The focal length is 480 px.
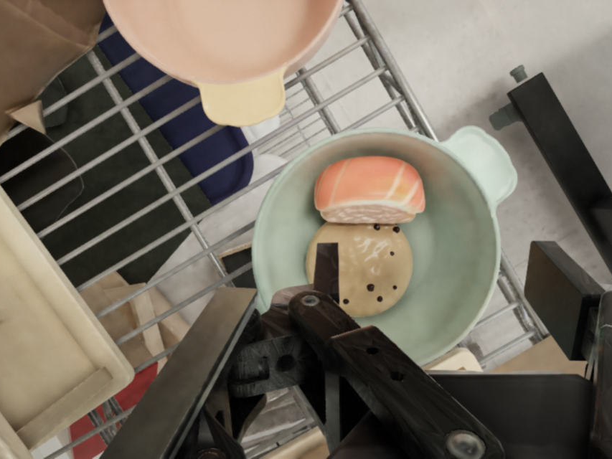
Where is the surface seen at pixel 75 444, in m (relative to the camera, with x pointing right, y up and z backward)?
(-0.141, -0.132, -0.300)

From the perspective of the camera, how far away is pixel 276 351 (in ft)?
0.390

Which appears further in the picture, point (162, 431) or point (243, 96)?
point (243, 96)

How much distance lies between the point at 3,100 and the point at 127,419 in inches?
10.11

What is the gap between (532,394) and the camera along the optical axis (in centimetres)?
9.2

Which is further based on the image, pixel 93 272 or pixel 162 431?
pixel 93 272

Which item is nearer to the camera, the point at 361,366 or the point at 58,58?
the point at 361,366

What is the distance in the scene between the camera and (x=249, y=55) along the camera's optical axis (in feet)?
0.900

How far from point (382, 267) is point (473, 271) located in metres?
0.048

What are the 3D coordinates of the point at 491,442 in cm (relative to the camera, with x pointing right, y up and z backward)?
(2.8, -3.2, -7.3)

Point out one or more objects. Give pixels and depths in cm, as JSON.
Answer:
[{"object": "toy sushi", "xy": [354, 189], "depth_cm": 24.1}]

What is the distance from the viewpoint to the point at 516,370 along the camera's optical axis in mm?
261

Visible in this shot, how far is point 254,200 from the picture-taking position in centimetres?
71.0

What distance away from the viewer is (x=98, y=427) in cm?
30.0

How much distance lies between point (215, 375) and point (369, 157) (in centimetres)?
17.8

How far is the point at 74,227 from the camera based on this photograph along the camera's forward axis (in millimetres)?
648

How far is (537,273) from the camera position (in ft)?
0.509

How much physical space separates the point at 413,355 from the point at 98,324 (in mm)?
184
